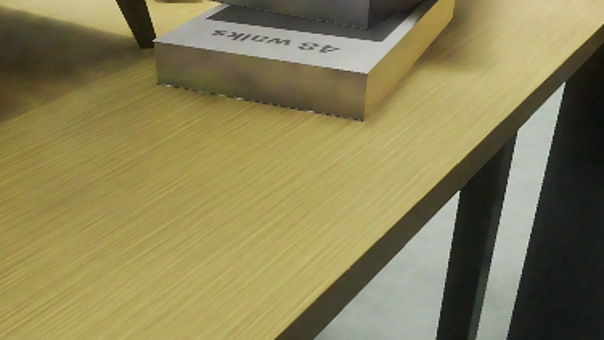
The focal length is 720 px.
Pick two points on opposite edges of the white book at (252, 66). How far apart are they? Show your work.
Physical span ≈ 22.1 cm
Opposite edges: (157, 75), (424, 50)
Span in the image = sqrt((424 - 157)^2 + (75 - 50)^2) = 268 px
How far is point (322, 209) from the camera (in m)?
0.400
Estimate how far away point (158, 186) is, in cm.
42.7
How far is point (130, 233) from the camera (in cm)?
38.4
